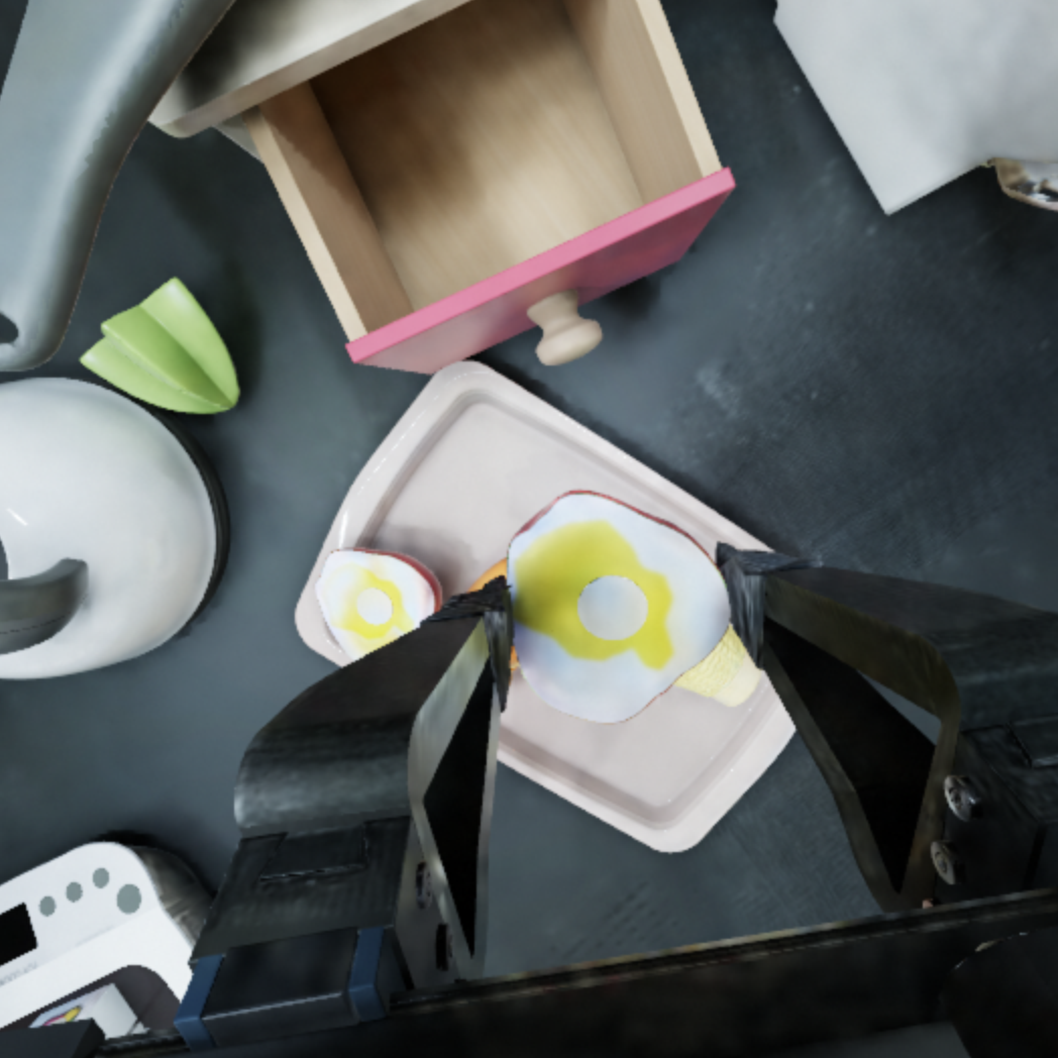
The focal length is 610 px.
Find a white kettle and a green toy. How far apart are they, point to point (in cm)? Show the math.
White kettle: pixel (15, 530), depth ≈ 20.7 cm
Green toy: pixel (170, 360), depth ≈ 23.2 cm
Offset across the image ≈ 7.2 cm
Depth offset = 23.2 − 20.7 = 2.5 cm
Straight-line distance = √(offset across the image² + depth offset²) = √(7.2² + 2.5²) = 7.6 cm
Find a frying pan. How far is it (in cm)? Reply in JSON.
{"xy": [41, 213], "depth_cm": 11.7}
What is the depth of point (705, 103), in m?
0.251
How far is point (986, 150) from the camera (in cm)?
19.0
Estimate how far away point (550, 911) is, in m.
0.307
